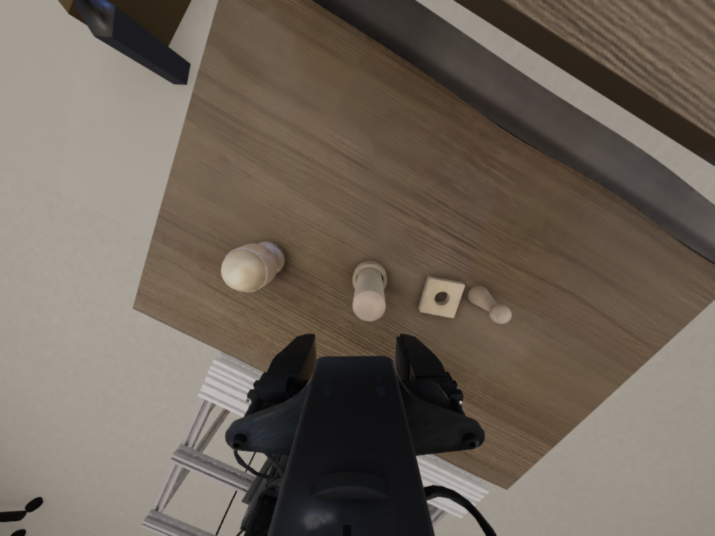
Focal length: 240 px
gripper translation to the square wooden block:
10 centimetres right, 0 centimetres up, 13 centimetres forward.
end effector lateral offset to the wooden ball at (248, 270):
10 centimetres left.
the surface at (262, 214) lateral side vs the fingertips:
Left.
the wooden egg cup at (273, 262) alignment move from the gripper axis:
Go 9 centimetres left and 4 centimetres up.
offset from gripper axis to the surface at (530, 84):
The gripper should go 17 centimetres right and 21 centimetres up.
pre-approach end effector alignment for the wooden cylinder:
1 centimetre right, 1 centimetre up.
